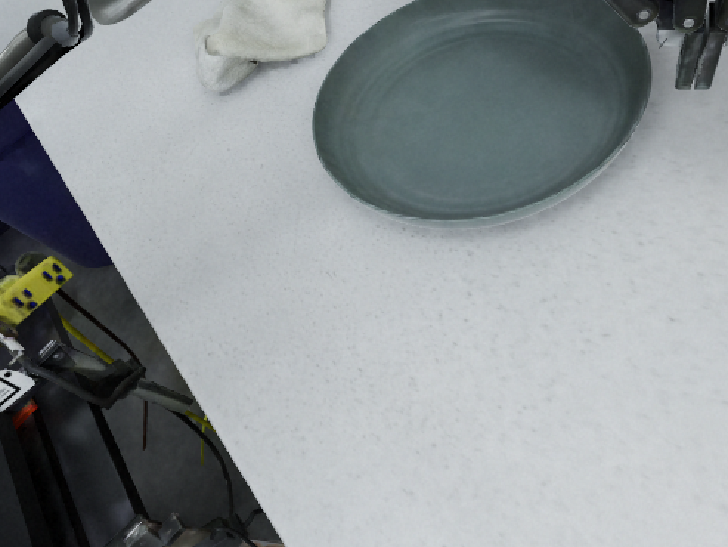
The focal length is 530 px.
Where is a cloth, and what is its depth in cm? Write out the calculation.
Pixel: (290, 30)
Endpoints: (194, 56), (326, 0)
Span in pixels = sqrt((326 - 194)**2 + (56 - 0)**2) = 143 px
Real span ~ 15.5 cm
Depth = focal length * real span / span in pixels = 530 * 15.5 / 143 = 57.4 cm
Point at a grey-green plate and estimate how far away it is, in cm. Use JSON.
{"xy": [458, 68], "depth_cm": 46.0}
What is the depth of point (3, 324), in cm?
56.2
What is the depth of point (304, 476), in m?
0.324
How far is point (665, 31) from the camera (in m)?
0.250
